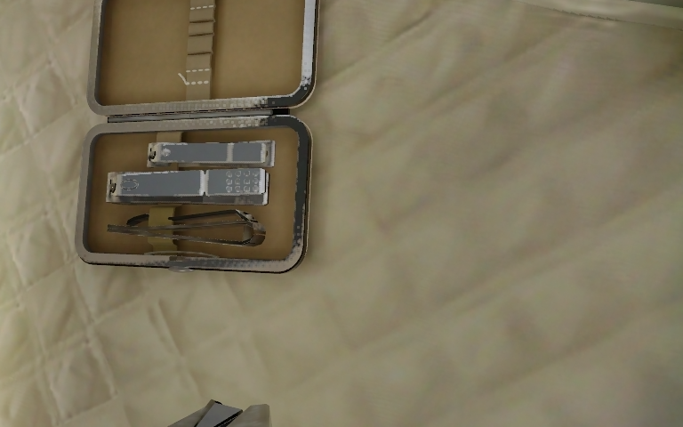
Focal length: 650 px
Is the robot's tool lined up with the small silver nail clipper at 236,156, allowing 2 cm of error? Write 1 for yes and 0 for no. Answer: 0
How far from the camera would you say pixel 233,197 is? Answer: 25.4 cm.
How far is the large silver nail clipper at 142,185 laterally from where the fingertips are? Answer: Left by 6.4 cm.
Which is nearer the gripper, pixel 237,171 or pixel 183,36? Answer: Pixel 237,171.
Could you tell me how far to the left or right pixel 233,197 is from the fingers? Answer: Left by 2.7 cm.
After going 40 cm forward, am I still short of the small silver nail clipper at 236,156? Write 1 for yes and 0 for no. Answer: 0
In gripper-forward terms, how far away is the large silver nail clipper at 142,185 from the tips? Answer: 15.7 cm.
